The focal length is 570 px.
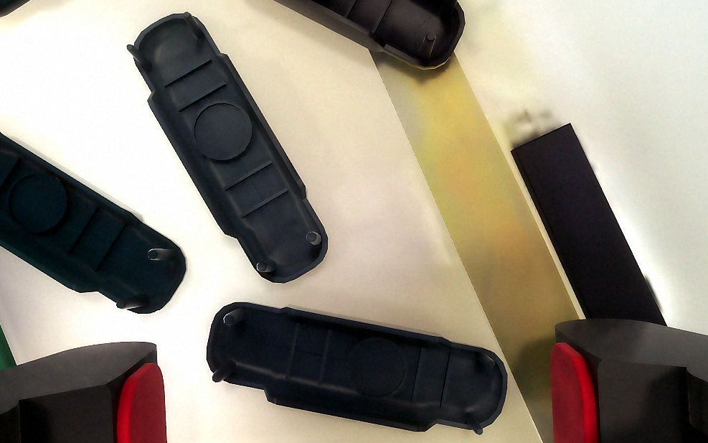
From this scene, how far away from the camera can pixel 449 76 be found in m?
0.18

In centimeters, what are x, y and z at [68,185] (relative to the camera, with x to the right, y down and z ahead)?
(-8.9, -1.1, 17.9)

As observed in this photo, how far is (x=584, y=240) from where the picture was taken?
17.6 cm

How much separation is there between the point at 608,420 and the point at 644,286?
3.05 inches

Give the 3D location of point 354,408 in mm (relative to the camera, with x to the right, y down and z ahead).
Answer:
(0, 55, 168)

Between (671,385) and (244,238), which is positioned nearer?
(671,385)

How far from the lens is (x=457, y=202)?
181 millimetres

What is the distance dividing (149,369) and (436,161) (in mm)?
104

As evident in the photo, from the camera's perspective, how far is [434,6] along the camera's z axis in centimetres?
18.3

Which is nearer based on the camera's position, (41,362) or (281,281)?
(41,362)

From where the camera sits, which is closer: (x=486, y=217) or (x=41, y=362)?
(x=41, y=362)

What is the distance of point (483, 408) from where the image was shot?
175mm

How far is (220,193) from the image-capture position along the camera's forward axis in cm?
17.9

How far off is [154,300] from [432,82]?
0.365 feet

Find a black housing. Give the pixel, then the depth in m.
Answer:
(28, 212), 0.177 m

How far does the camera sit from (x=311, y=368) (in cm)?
17.6

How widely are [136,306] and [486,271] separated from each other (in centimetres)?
10.7

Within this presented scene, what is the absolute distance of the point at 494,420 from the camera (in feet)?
0.56
